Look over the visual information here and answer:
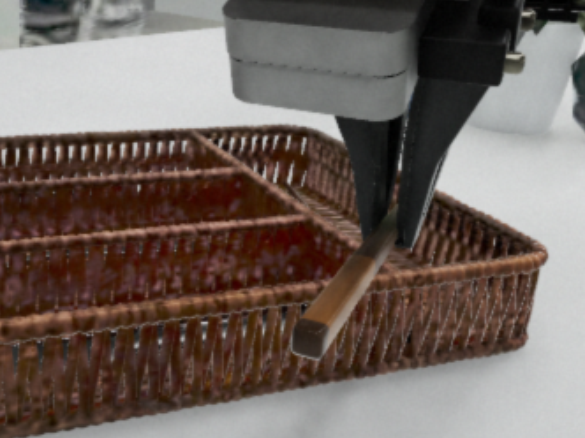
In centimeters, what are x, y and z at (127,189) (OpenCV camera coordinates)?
(-9.4, -1.7, 44.9)

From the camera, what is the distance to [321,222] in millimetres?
413

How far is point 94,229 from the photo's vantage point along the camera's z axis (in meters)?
0.449

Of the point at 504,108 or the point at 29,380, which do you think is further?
the point at 504,108

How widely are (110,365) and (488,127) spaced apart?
0.635 metres

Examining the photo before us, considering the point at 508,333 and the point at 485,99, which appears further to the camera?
the point at 485,99

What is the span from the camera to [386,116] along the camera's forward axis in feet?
0.592

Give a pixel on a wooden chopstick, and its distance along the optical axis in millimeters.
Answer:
(340, 289), 213 millimeters

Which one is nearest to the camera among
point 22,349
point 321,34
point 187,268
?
point 321,34

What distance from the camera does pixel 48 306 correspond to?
0.363m

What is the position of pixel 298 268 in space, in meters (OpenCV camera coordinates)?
(0.003, 0.026, 0.431)

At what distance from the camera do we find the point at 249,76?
0.600 feet

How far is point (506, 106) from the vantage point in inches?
33.06

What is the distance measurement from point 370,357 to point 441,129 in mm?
161

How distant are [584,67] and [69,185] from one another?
1.926ft

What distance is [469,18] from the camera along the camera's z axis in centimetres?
17.9

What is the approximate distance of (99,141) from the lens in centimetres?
50.6

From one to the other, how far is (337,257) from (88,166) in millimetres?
197
